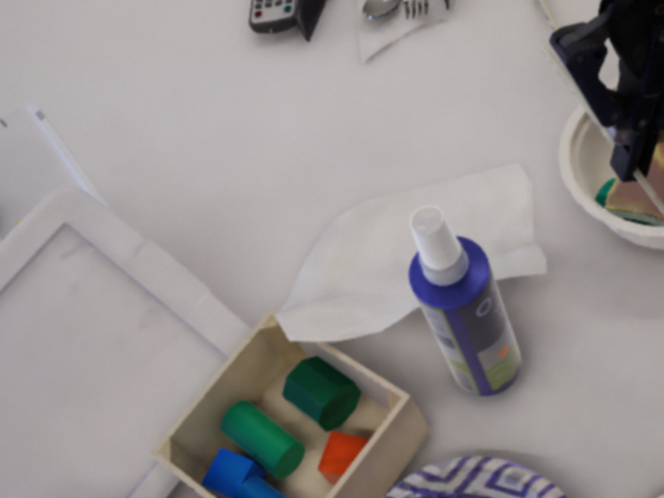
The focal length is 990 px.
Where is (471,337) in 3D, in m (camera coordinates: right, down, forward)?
(0.088, 0.056, 0.622)

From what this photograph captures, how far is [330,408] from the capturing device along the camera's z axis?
69.4 centimetres

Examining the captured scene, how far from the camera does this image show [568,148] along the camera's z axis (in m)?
0.718

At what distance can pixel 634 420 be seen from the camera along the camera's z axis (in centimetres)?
65.6

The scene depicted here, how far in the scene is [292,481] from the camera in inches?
27.68

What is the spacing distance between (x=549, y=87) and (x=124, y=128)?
1.328 feet

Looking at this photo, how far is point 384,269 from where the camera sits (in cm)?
78.1

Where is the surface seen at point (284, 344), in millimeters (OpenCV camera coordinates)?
(-35, 71, 732)

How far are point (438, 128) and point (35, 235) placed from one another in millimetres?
341

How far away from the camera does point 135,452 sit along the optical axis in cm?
71.4

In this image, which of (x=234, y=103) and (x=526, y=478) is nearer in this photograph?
(x=526, y=478)

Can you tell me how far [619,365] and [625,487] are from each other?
0.088 metres

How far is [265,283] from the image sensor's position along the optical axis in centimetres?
81.0

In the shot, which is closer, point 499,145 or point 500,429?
point 500,429

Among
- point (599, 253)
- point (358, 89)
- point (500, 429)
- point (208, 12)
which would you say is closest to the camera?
point (500, 429)

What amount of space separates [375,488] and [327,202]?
0.873 ft

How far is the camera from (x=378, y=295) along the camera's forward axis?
0.725 metres
